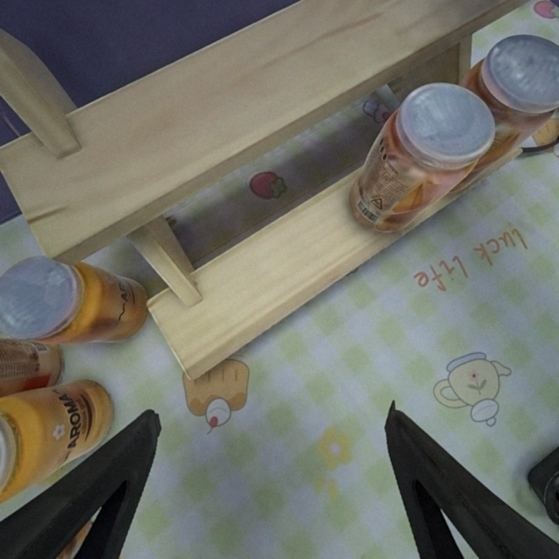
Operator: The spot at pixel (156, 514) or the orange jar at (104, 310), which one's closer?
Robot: The orange jar at (104, 310)
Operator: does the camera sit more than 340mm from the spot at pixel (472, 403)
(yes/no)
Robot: No
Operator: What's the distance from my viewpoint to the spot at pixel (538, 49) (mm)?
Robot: 155mm
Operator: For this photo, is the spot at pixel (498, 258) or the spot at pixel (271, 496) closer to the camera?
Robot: The spot at pixel (271, 496)
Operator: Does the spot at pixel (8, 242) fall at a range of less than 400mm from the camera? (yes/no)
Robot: Yes
